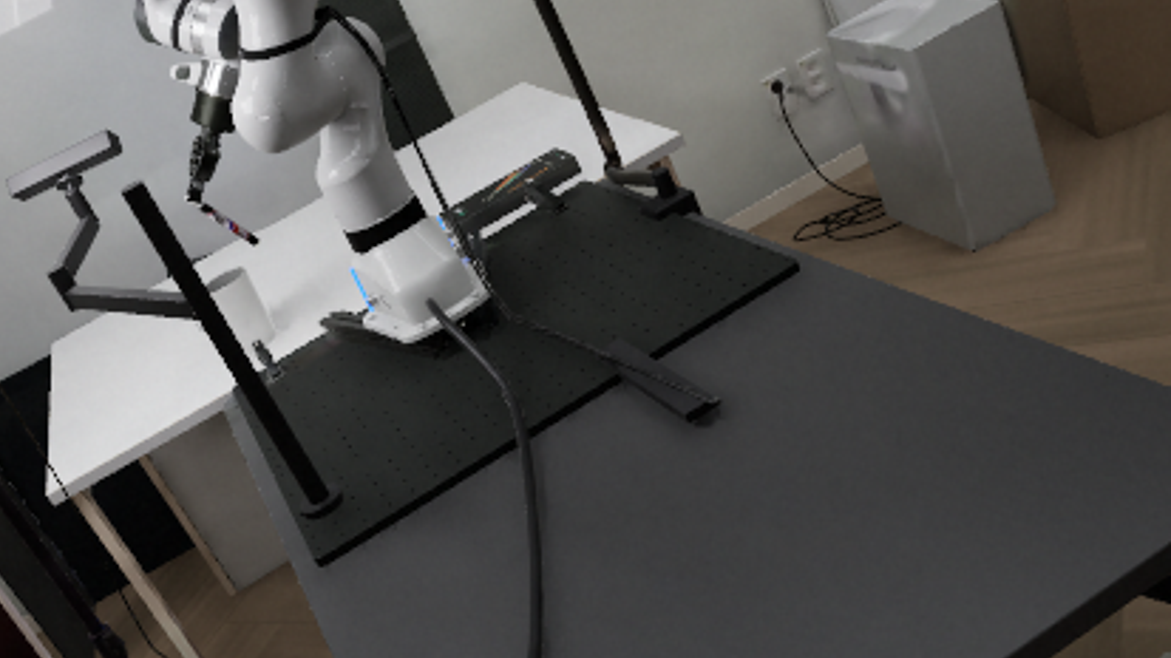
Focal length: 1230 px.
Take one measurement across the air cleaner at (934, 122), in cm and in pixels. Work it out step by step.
Physical size ≈ 40.0 cm
Endpoints: (863, 147), (1026, 92)
Size in pixels = √((1026 - 863)² + (147 - 92)²) = 172 px
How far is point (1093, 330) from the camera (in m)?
2.34
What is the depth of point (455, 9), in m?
3.00
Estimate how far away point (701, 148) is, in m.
3.27
